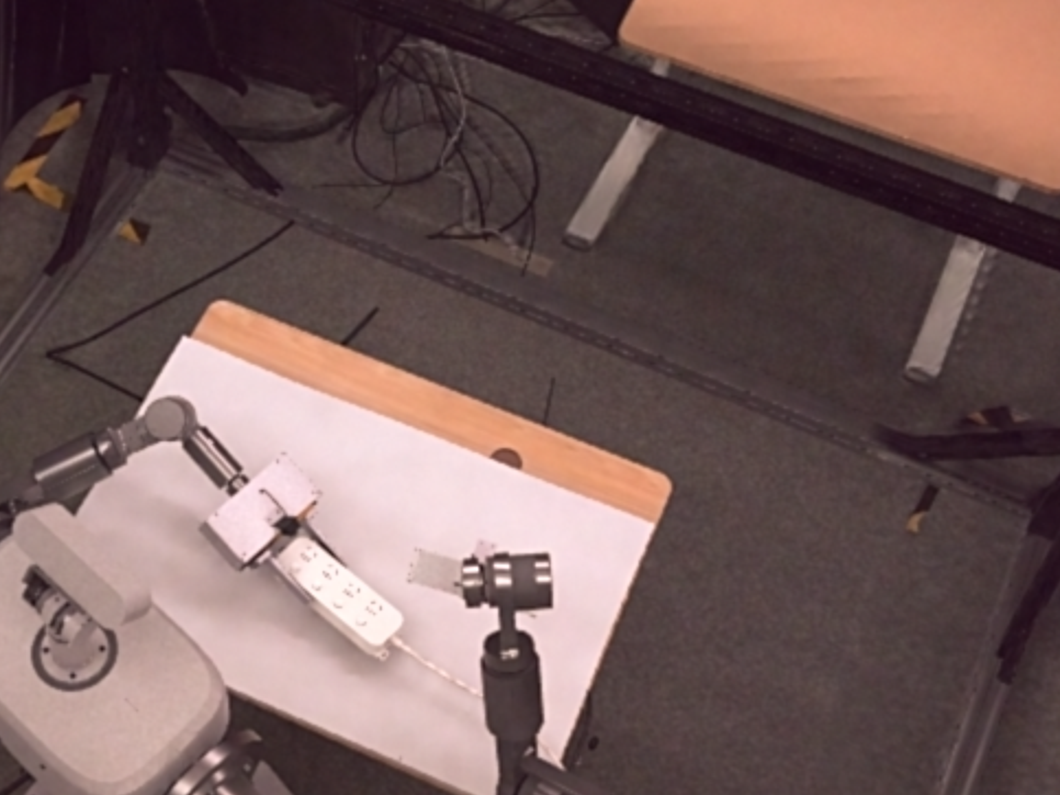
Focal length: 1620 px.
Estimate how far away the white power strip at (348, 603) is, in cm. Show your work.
Real size ≈ 22.3 cm
Edges: (281, 548), (399, 646)
Size in the image = sqrt((399 - 281)^2 + (646 - 548)^2) = 153 px
Distance = focal length * real size / size in the image = 1620 * 22.3 / 153 = 236.1 cm
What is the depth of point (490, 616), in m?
2.372
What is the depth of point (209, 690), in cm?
169.2
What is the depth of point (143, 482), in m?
2.473
